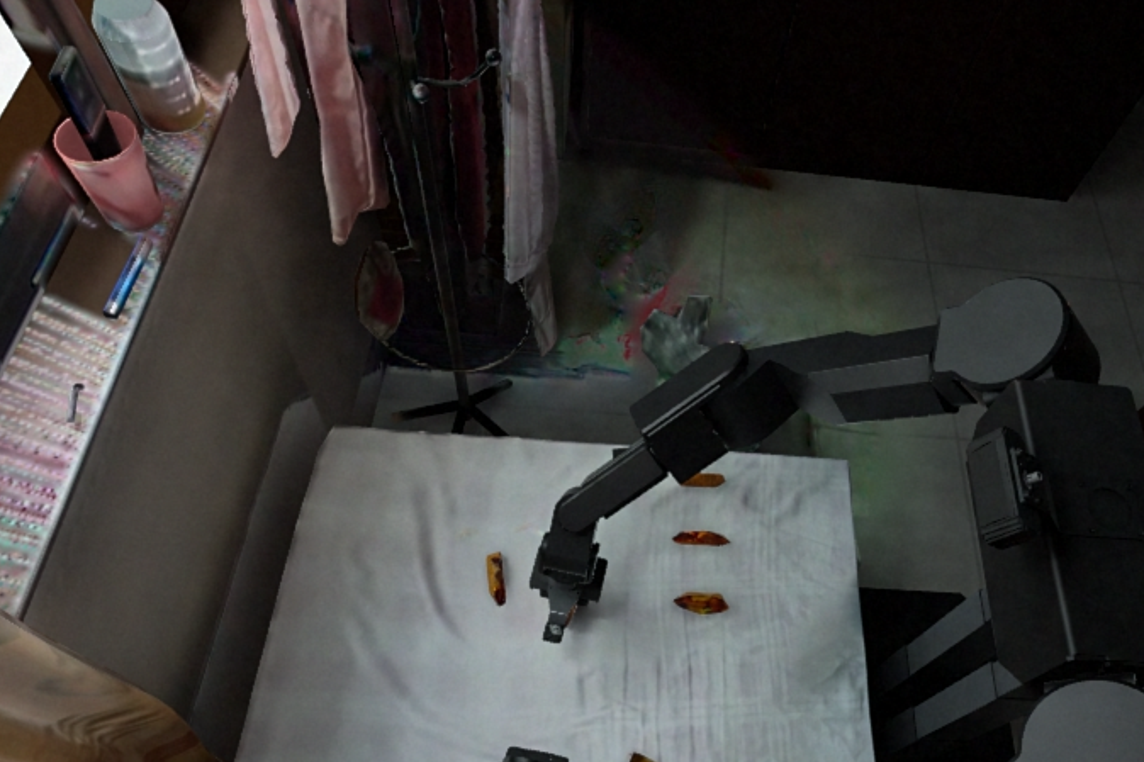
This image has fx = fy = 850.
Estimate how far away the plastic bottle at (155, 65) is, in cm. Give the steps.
True size ≈ 8.1 cm
Opposite edges: (122, 83), (182, 52)
Size in the image = √((182 - 122)² + (83 - 52)²) = 68 px
Distance from the camera = focal length × true size / size in the image = 850 × 8.1 / 68 = 101.2 cm
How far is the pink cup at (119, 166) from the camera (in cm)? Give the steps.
True size ≈ 7.7 cm
Opposite edges: (85, 190), (144, 150)
Size in the image = √((144 - 85)² + (190 - 150)²) = 71 px
Distance from the camera = focal length × true size / size in the image = 850 × 7.7 / 71 = 92.2 cm
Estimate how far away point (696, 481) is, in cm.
142.8
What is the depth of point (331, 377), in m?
1.678
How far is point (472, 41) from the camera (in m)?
1.202
